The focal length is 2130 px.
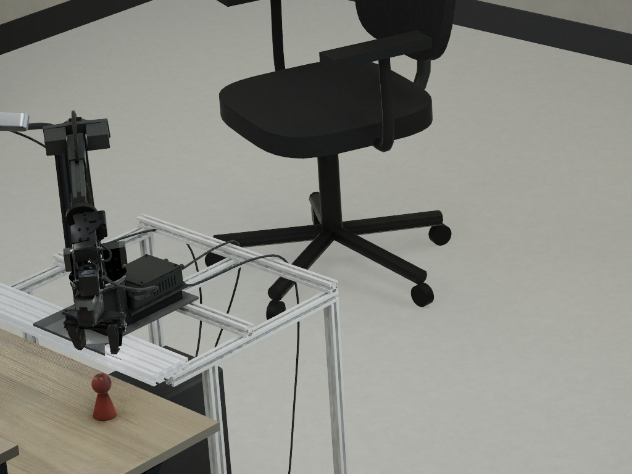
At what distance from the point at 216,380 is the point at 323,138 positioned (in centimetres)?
155.8

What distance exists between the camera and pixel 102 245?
3232 mm

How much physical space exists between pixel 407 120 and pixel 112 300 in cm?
170.0

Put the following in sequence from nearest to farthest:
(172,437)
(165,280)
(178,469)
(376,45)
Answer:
1. (172,437)
2. (165,280)
3. (178,469)
4. (376,45)

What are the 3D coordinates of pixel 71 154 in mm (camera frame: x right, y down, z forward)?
(-384, -130, 3355)

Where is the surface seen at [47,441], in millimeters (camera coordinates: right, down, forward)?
(-412, 314, 3269)

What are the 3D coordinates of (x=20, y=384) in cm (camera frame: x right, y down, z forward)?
(-47.8, 23.9, 344.5)

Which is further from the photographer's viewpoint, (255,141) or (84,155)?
(255,141)

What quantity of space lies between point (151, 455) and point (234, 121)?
210.8 cm

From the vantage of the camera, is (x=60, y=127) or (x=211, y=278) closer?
(x=60, y=127)

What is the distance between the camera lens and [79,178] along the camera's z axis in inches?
130.98

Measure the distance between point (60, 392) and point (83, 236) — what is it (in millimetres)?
326

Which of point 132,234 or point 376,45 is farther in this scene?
point 376,45

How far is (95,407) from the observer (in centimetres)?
332.1

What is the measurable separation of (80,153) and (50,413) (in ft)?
1.351

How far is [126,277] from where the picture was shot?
358.8 cm

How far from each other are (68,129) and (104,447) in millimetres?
525

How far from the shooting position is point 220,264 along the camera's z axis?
3881 millimetres

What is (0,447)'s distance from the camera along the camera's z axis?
9.803ft

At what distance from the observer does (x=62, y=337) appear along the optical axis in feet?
11.775

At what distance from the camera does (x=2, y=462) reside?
297.8 centimetres

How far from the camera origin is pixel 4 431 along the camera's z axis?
330.7cm

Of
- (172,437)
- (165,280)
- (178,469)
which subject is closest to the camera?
(172,437)
